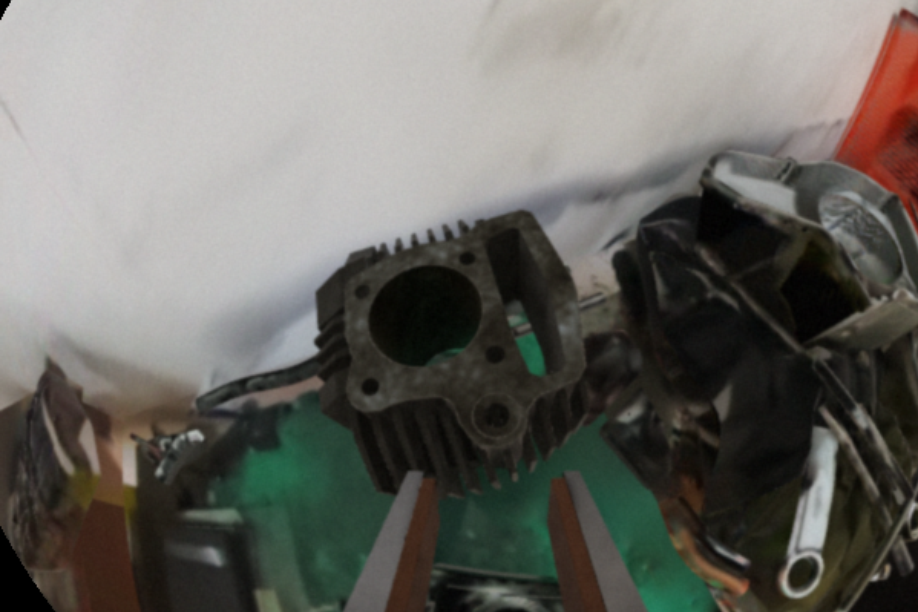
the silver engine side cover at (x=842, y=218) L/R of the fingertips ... right
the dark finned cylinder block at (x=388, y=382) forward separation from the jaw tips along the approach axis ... 7.5 centimetres
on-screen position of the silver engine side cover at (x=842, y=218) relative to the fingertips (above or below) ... above
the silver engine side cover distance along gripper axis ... 14.1 centimetres
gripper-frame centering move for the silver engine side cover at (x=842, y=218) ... 28.4 centimetres to the right, 8.8 centimetres up
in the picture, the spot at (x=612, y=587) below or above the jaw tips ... below
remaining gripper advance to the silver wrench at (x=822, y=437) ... 8.0 centimetres
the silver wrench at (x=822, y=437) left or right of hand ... right
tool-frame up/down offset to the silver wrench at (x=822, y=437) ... 5.9 centimetres down
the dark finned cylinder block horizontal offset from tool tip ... 4.4 centimetres to the left
